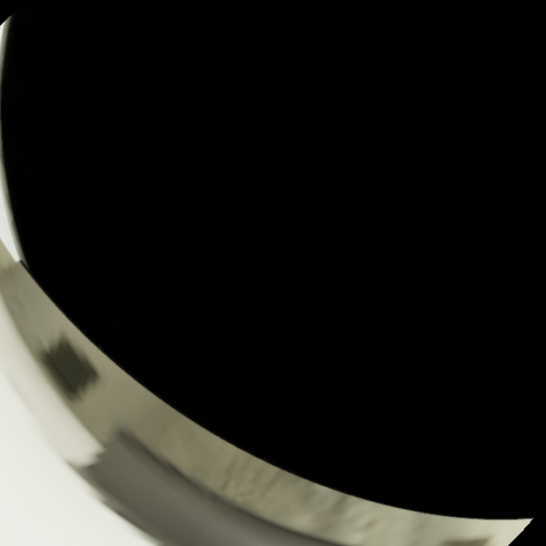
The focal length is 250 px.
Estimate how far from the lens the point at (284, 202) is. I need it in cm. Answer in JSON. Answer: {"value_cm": 40.4}
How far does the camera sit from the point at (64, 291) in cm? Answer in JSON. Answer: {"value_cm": 117.5}
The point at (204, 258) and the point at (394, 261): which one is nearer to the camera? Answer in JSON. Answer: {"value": "point at (394, 261)"}
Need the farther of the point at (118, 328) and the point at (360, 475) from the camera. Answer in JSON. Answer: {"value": "point at (118, 328)"}
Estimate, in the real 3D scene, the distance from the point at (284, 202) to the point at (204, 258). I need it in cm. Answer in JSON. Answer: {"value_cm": 22.7}
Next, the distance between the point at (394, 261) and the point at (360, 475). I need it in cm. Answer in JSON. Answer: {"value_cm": 90.0}
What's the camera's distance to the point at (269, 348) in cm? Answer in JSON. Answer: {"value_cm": 57.7}
